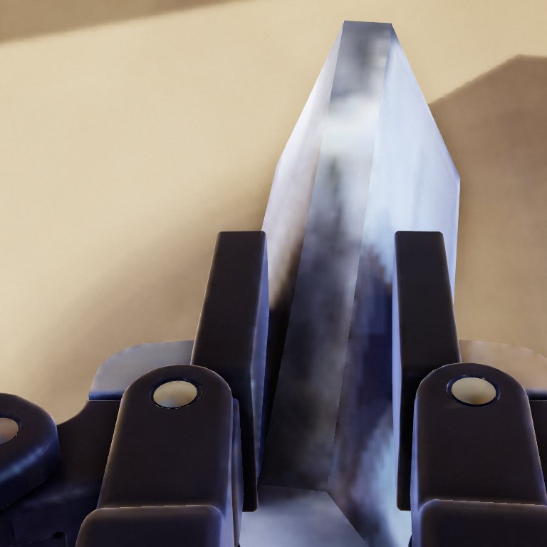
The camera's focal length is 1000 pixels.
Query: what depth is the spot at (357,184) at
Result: 152 mm.
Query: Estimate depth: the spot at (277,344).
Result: 139 mm.
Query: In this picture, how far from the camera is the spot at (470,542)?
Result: 80 mm.
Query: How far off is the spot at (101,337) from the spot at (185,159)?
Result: 43 mm.
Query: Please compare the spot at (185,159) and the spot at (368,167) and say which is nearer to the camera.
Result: The spot at (368,167).
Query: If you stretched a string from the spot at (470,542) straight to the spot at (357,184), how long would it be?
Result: 80 mm.
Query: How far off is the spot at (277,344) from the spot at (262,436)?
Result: 15 mm.
